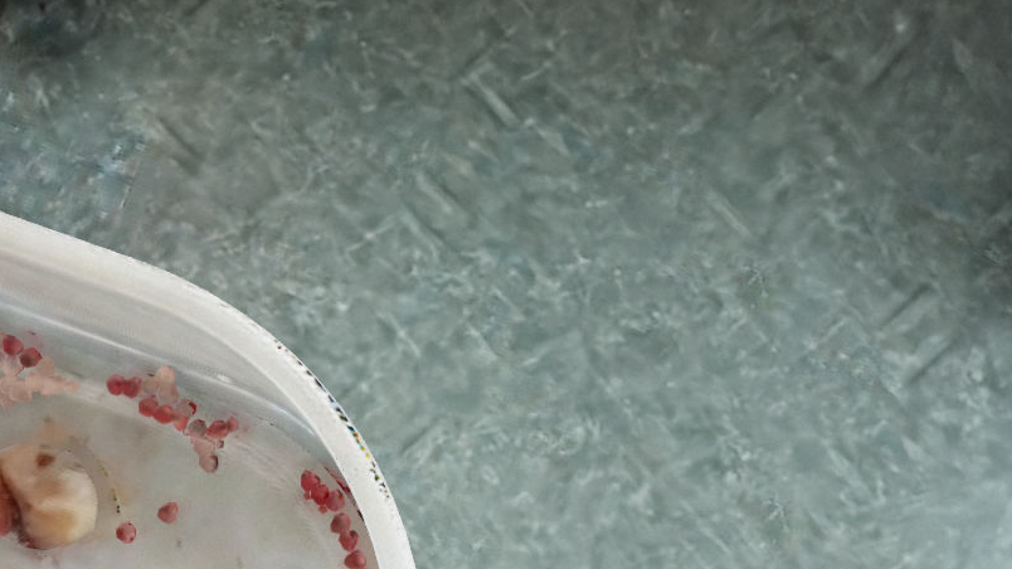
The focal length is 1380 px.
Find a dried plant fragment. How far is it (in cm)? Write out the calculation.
Pixel: (18, 507)
Edges: (30, 444), (30, 548)
Apparent size = 548 − 444 = 104 px
Real size ≈ 2.4 cm
Depth = focal length × real size ÷ apparent size = 1380 × 2.4 ÷ 104 = 31.8 cm
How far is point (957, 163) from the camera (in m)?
0.33
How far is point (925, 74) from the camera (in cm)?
32.9
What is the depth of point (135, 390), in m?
0.32
